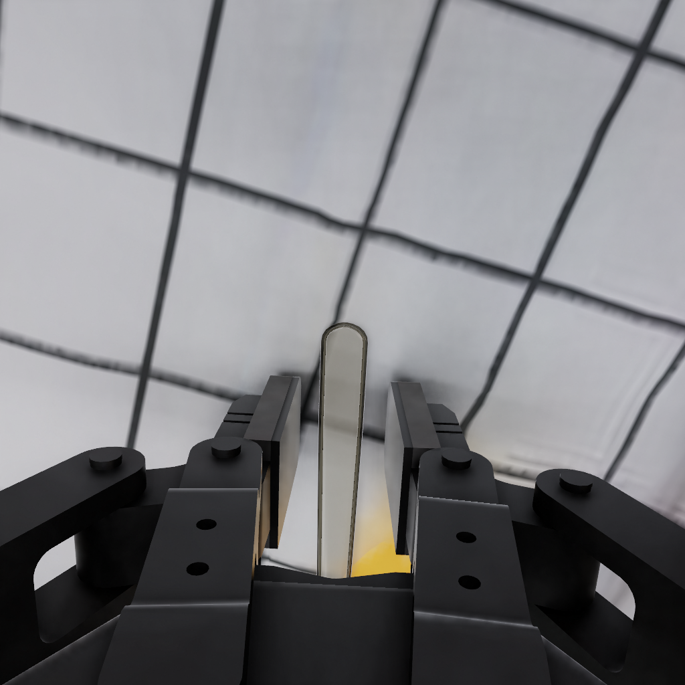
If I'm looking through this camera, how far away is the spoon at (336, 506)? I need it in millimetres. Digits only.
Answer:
172
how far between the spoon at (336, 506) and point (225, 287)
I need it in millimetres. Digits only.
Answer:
62
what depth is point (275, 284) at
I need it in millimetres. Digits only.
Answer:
149
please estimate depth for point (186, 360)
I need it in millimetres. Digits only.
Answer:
158
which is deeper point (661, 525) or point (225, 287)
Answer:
point (225, 287)
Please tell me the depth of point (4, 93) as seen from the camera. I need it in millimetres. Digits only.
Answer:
132
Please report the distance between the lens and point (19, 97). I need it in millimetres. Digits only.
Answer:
132
